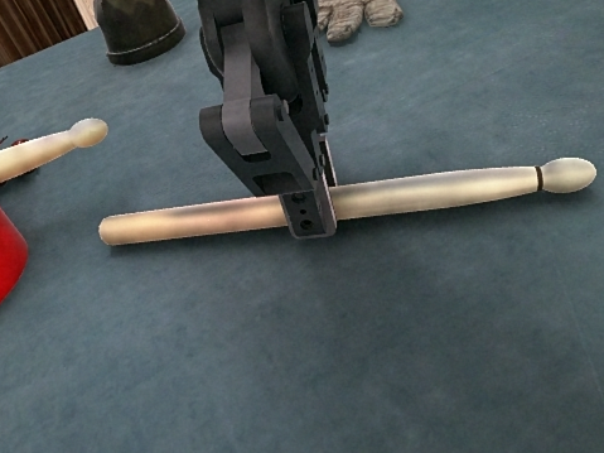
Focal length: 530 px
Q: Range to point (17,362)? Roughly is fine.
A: About 10 inches.
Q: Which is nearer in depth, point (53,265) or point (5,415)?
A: Point (5,415).
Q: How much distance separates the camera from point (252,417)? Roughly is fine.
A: About 8 inches.
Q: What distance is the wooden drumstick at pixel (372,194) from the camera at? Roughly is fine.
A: About 10 inches.
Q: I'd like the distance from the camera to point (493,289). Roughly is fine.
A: About 8 inches.
